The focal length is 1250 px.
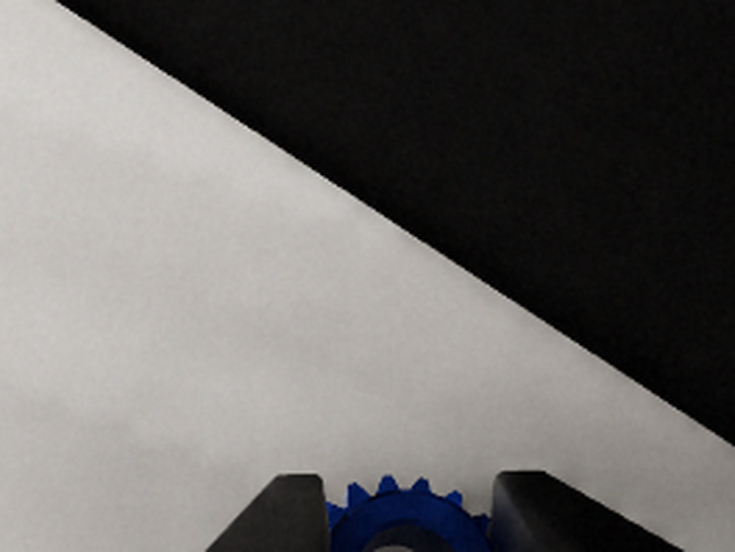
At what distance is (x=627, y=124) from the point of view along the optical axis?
0.165 m

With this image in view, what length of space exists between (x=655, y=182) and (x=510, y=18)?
2.9 centimetres

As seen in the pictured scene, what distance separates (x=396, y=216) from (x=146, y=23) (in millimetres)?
43

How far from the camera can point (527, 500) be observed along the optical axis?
98 millimetres

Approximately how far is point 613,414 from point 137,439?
0.054 m

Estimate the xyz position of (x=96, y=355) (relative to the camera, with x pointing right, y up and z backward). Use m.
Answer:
(-0.031, -0.009, -0.142)

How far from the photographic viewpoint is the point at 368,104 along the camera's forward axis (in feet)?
0.537

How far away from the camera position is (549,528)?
9.2 cm

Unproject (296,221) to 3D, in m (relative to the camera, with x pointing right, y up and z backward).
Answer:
(-0.009, 0.007, -0.150)

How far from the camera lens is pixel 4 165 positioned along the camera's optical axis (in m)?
0.150

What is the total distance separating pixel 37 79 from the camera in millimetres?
155

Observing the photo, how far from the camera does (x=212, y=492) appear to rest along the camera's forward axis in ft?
0.451

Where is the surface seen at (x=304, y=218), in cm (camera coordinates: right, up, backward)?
(-0.8, 0.7, -15.0)

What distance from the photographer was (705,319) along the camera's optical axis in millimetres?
156

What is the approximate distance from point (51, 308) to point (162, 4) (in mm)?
48

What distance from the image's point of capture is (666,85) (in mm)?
167

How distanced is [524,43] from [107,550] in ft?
0.279
